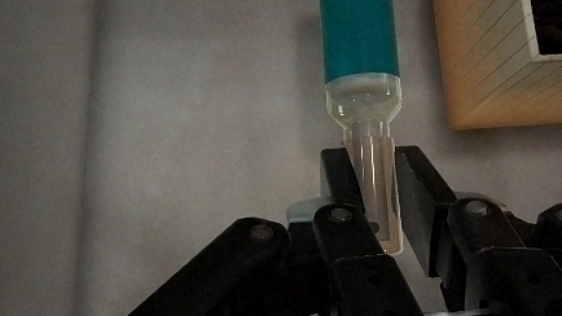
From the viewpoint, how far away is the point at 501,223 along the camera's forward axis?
0.402ft

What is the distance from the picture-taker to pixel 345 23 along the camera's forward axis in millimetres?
170

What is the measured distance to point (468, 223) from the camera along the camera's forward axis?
4.80 inches

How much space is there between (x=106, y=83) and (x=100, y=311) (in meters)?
0.091

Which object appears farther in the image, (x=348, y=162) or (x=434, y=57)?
(x=434, y=57)

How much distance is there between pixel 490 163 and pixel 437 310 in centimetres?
6.2

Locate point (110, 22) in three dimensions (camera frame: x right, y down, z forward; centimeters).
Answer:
(-7.2, -5.7, 24.1)

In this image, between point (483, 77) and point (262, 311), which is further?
point (483, 77)

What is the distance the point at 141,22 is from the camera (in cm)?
24.1

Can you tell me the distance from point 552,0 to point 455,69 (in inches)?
1.61

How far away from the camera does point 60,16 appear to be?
0.202 metres

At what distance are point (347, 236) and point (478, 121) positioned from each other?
12.3 cm

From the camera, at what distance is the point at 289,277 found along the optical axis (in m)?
0.121

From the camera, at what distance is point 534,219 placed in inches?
8.90

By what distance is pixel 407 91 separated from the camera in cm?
23.6

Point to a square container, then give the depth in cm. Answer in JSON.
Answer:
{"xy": [514, 70], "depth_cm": 16.6}

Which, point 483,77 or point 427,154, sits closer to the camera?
point 483,77

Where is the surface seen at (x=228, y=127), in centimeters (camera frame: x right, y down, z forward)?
(-2.1, -1.2, 23.3)
